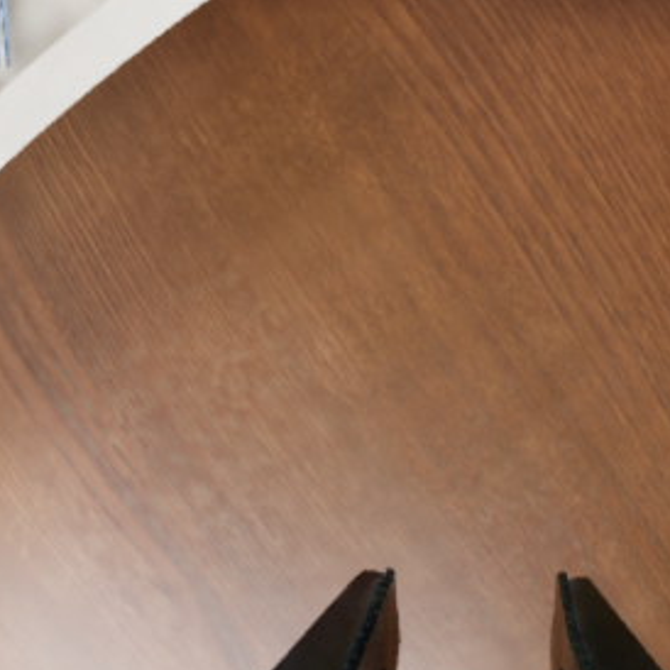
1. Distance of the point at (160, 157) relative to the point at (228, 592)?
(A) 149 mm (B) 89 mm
A
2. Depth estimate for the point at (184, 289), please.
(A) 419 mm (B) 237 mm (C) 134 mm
B
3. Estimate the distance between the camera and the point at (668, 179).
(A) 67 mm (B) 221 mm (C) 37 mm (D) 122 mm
B
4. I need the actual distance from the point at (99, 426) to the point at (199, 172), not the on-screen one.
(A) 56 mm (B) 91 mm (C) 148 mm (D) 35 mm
B
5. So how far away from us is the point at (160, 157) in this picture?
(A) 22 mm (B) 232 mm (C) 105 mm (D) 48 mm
B
